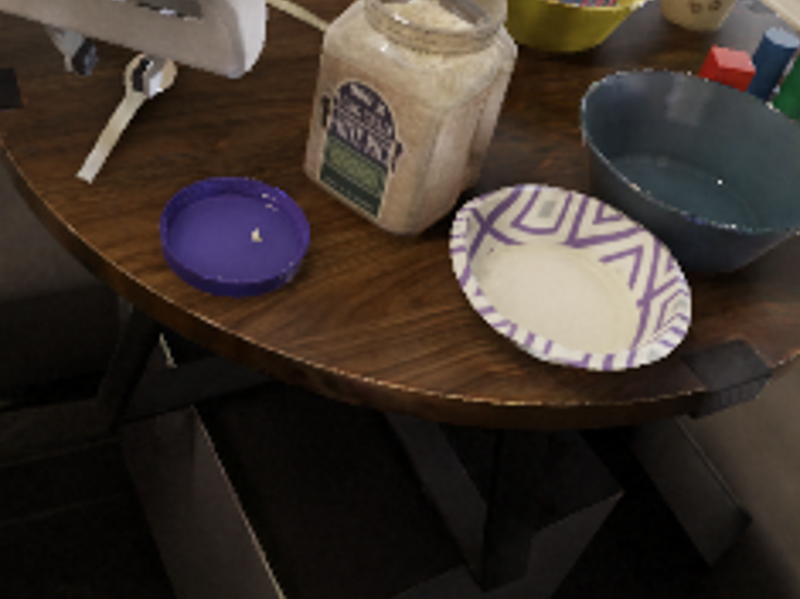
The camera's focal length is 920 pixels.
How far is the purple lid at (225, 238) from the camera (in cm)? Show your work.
True size ≈ 9.6 cm
Opposite edges: (160, 238), (308, 238)
Size in pixels = 308 - 160 = 148 px
Depth = focal length · true size / size in pixels = 920 · 9.6 / 148 = 59.7 cm
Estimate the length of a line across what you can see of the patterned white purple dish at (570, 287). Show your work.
True size ≈ 14.7 cm
Opposite edges: (453, 221), (683, 336)
Size in pixels = √((683 - 453)² + (336 - 221)²) = 257 px
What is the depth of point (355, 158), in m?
0.600
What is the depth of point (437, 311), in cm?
57.0
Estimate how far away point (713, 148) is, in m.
0.699
